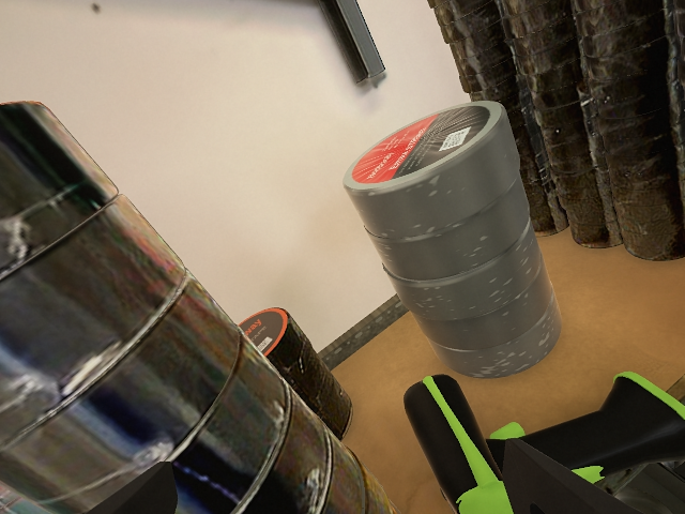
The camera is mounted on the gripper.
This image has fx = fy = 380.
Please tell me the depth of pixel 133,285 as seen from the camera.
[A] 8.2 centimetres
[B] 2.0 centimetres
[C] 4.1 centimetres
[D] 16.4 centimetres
D
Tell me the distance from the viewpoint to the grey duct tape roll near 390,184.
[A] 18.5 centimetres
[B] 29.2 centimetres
B
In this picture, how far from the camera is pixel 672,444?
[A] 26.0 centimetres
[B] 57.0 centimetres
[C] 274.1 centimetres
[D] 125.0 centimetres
A
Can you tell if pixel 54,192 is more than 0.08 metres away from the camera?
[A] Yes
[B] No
A
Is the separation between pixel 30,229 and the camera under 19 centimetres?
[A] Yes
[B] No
A
